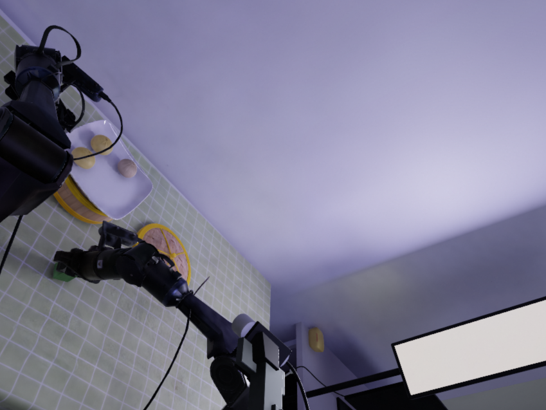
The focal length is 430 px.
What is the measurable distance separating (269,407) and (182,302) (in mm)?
341

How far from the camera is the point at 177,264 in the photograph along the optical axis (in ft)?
4.016

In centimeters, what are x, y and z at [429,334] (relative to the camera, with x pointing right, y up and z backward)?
(54.1, -44.7, -148.0)

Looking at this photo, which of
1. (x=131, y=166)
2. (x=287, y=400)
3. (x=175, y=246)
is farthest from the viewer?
(x=287, y=400)

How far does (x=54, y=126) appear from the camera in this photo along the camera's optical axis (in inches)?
20.18

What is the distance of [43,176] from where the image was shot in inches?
18.77

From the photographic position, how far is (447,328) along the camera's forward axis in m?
1.460

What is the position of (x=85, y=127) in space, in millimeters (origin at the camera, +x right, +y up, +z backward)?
(-466, 192, -1050)

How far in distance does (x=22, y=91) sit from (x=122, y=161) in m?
0.536

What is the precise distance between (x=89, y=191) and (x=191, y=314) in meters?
0.440

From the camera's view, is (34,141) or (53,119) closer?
(34,141)

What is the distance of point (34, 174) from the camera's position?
471mm

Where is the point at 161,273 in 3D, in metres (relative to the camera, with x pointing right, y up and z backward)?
(-0.196, -0.121, -0.745)

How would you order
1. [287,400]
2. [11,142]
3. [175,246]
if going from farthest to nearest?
[287,400] > [175,246] > [11,142]

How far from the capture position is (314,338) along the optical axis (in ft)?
6.180

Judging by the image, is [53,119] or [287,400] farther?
[287,400]

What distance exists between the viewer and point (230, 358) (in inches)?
27.22

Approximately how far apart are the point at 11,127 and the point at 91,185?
0.575m

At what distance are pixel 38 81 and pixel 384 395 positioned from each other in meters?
1.622

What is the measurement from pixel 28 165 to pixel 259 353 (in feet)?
1.075

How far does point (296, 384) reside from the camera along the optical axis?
2103 mm

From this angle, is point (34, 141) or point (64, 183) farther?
point (64, 183)

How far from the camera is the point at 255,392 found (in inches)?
17.58
